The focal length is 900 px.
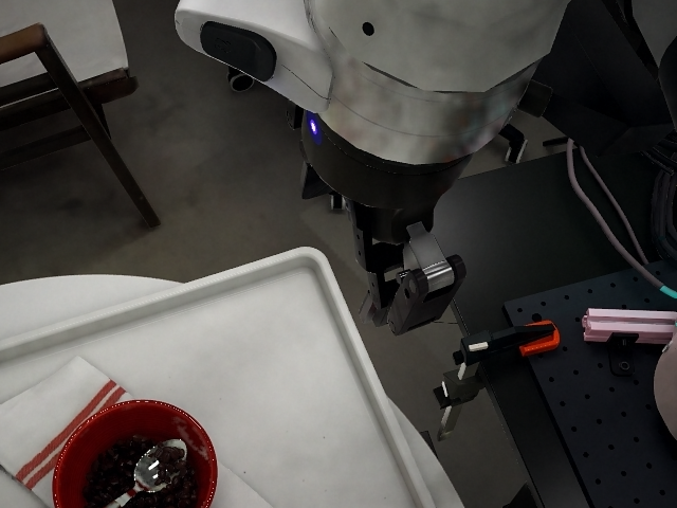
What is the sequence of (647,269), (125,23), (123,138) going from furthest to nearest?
(125,23) → (123,138) → (647,269)

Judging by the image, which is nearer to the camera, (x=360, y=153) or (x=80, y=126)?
(x=360, y=153)

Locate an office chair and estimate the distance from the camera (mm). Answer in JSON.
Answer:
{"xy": [518, 146], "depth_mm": 2049}

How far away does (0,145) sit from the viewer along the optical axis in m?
2.10

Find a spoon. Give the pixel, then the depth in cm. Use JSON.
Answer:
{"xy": [143, 474], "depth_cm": 95.0}

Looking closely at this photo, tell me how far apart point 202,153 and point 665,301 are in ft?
4.57

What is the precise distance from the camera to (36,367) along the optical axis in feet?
3.39

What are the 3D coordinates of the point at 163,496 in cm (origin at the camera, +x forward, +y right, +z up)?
(94.6, -18.3, -25.4)

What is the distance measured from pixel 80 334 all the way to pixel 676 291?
654mm

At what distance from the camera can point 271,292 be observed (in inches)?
43.01

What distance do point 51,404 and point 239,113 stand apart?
1.27m

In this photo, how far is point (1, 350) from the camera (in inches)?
40.05

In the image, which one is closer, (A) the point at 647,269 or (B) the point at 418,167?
(B) the point at 418,167

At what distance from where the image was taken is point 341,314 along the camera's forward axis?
105.4 cm

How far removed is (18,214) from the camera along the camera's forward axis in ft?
6.57

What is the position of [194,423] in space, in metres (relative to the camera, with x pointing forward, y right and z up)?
(0.940, -0.150, -0.177)

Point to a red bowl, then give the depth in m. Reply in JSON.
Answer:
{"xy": [117, 425], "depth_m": 0.962}

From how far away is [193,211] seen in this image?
6.632ft

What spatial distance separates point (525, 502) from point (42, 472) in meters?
0.55

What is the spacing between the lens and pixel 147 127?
2.14 m
